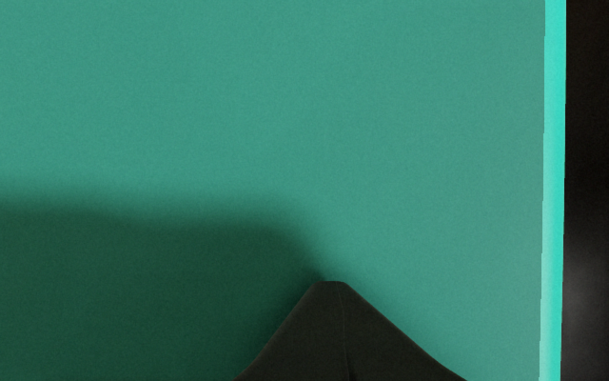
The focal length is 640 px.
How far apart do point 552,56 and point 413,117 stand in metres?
0.02

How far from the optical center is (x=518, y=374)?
0.08 m

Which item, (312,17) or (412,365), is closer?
(412,365)

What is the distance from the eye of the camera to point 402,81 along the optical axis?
0.277 feet

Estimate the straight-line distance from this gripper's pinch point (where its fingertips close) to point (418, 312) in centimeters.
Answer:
1.2

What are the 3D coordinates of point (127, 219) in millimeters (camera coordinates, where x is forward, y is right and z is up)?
(89, -25, -4)

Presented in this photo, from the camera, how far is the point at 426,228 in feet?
0.28

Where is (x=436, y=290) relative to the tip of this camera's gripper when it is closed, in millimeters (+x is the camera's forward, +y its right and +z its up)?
(0, 14, 4)

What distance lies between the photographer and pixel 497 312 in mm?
82

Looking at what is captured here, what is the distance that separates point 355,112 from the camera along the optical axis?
8.5 centimetres

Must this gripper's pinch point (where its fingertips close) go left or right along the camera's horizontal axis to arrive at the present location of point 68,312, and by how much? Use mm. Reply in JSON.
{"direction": "left", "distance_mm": 36}

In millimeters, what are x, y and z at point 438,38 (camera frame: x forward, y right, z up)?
(84, 18, 20)

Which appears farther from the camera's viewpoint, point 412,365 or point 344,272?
point 344,272

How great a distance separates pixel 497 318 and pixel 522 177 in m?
0.02

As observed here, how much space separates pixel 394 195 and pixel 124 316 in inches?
1.61

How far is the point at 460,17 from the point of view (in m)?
0.08

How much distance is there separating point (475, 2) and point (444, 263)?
0.112 ft

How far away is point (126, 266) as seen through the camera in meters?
0.09

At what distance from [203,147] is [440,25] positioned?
3.6 centimetres

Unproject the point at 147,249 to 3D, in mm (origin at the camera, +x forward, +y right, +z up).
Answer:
(89, -22, -8)

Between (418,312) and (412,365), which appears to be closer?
(412,365)

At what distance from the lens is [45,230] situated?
9.1 centimetres

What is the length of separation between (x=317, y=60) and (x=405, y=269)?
0.03 meters

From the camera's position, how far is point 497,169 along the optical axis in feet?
0.27
